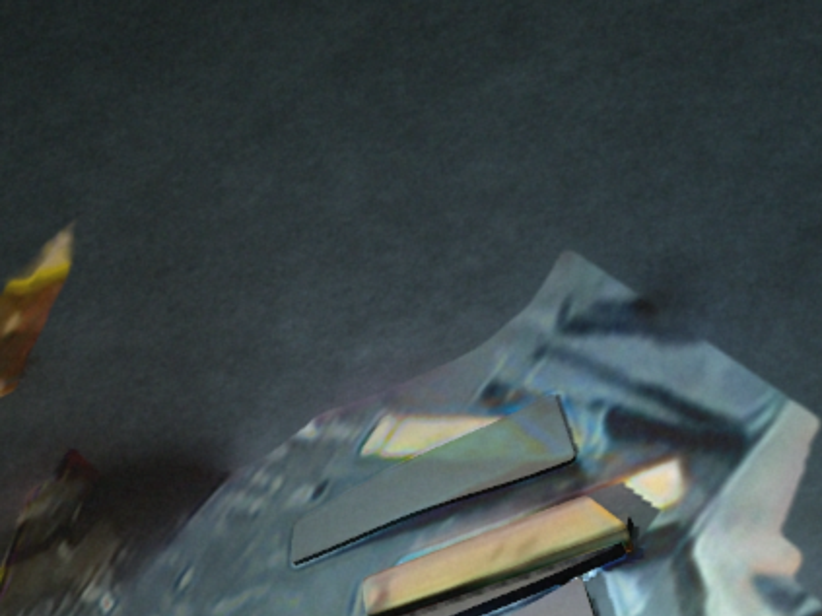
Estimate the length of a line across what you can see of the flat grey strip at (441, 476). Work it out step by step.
Real size ≈ 13.9 cm
Opposite edges: (293, 536), (565, 427)
Size in the image = √((565 − 293)² + (536 − 427)²) = 293 px
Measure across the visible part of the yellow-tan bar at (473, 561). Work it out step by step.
Real size ≈ 11.8 cm
Opposite edges: (363, 593), (619, 520)
Size in the image = √((619 − 363)² + (593 − 520)²) = 266 px
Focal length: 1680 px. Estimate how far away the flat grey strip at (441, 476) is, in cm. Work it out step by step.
Depth = focal length × real size / size in the image = 1680 × 13.9 / 293 = 79.7 cm
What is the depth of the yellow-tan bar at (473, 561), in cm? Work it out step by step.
Depth = focal length × real size / size in the image = 1680 × 11.8 / 266 = 74.5 cm
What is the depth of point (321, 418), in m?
0.857
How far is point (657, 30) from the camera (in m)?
1.007
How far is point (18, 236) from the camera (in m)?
1.072
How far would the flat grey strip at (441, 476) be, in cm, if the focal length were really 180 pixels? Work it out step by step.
Depth = focal length × real size / size in the image = 180 × 13.9 / 293 = 8.5 cm
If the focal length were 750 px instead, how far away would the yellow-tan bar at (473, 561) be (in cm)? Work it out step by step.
Depth = focal length × real size / size in the image = 750 × 11.8 / 266 = 33.3 cm
